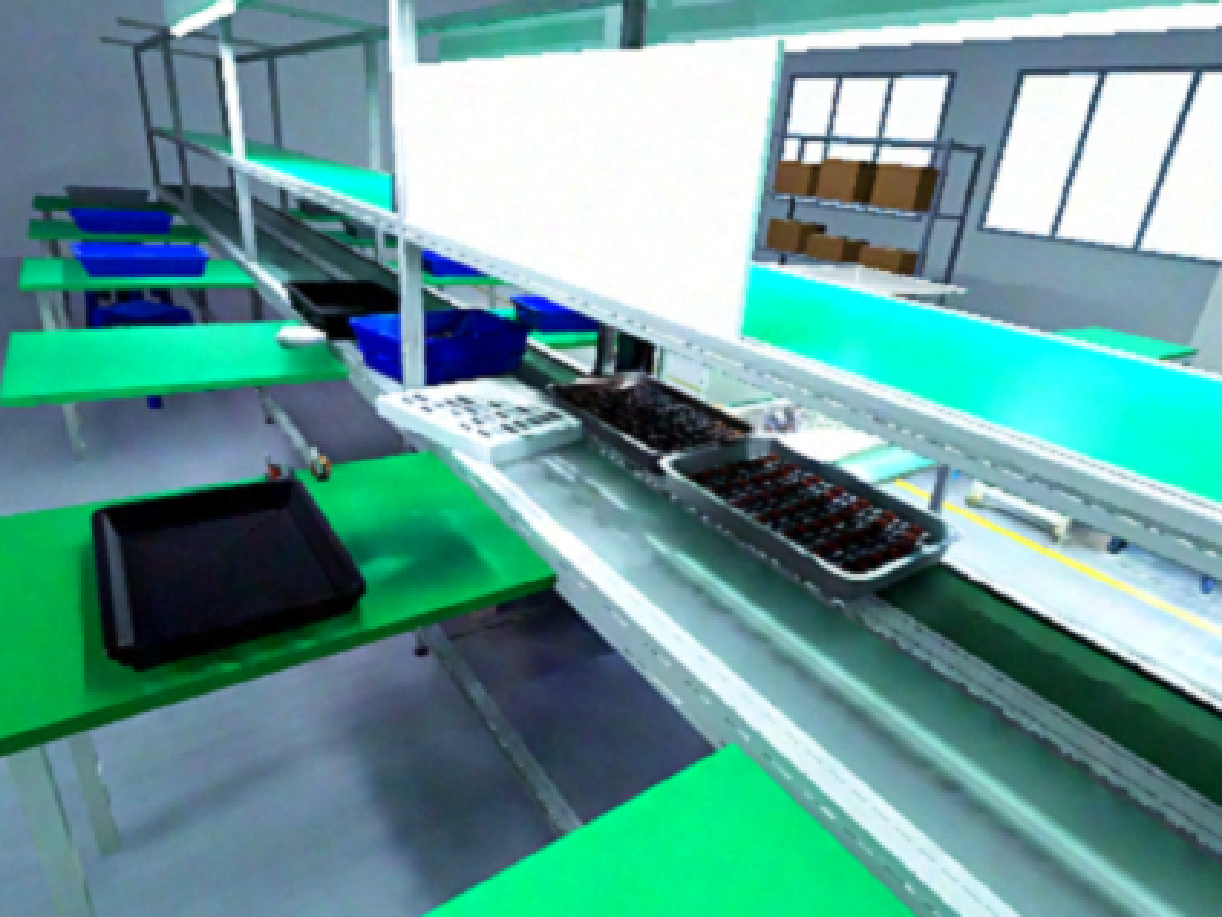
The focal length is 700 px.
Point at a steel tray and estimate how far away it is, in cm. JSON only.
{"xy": [817, 566], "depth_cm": 110.7}
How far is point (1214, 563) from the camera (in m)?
0.466
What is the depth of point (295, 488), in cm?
123.9
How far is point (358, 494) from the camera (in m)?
1.339
